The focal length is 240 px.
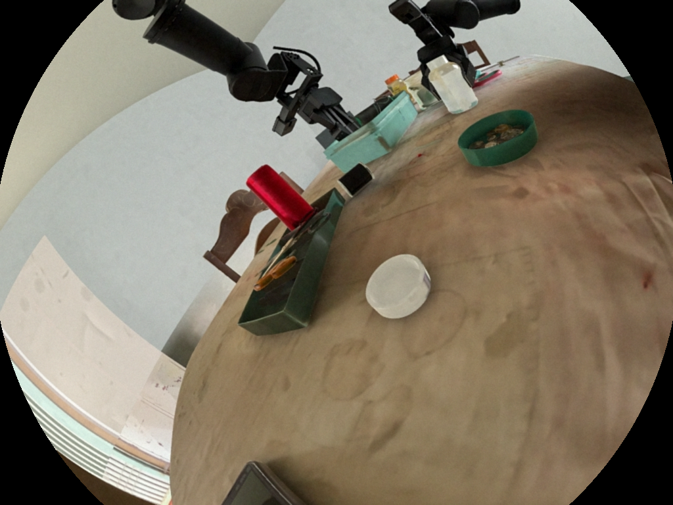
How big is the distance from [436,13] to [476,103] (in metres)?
0.29

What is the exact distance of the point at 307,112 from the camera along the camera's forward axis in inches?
15.54

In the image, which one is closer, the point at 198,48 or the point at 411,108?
the point at 198,48

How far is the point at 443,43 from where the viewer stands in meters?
0.27

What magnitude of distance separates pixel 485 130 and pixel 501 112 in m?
0.03

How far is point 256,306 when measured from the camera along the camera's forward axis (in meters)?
0.26

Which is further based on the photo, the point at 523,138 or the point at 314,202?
the point at 314,202

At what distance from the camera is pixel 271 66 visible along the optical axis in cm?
35.6

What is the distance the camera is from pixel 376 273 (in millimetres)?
161

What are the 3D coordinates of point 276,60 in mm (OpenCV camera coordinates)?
(-115, -369, 339)

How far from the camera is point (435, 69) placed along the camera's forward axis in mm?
270

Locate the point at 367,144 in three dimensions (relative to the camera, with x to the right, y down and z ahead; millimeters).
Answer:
(55, -191, 387)

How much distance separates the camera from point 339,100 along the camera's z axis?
1.322ft

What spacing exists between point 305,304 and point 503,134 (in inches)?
9.29

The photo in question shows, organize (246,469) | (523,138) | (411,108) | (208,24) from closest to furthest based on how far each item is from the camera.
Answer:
(246,469), (523,138), (208,24), (411,108)

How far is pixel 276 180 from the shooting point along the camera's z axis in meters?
0.30

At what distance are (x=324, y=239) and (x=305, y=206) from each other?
0.09m
